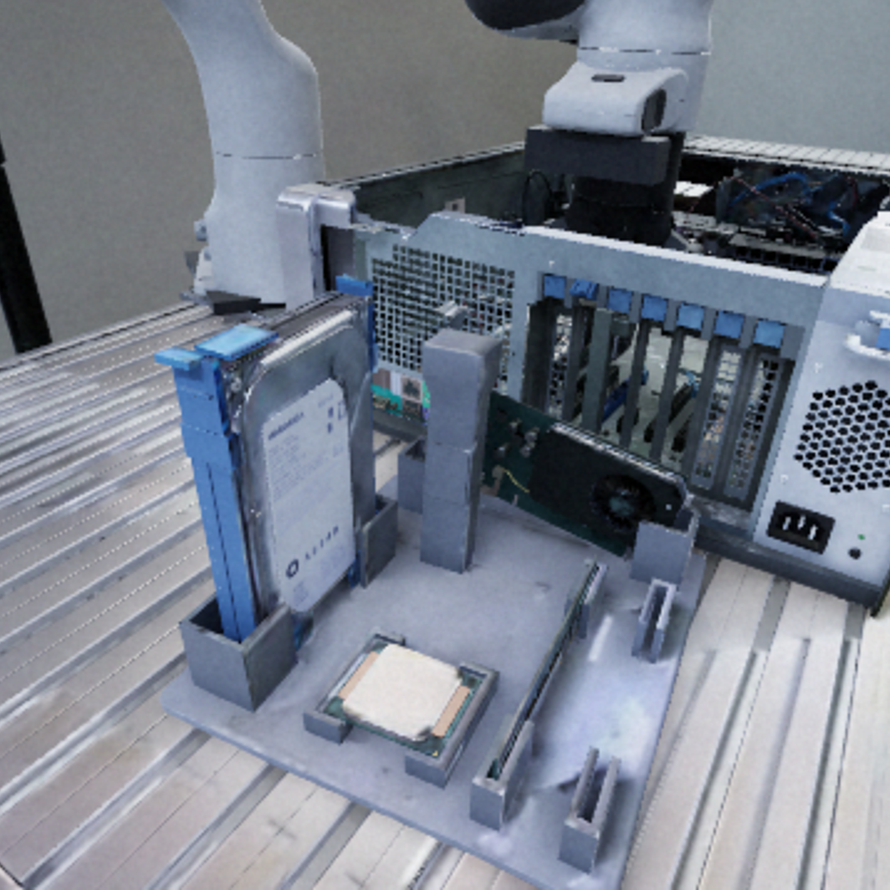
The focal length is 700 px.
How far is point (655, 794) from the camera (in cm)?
29.0
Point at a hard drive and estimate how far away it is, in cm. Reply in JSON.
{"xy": [282, 466], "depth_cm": 29.3}
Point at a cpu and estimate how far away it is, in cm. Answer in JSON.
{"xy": [399, 707], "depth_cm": 30.0}
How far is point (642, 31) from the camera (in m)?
0.436
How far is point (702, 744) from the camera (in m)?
0.311
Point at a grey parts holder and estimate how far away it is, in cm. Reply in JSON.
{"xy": [625, 655], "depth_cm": 34.7}
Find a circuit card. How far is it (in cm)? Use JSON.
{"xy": [592, 495], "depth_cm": 39.9}
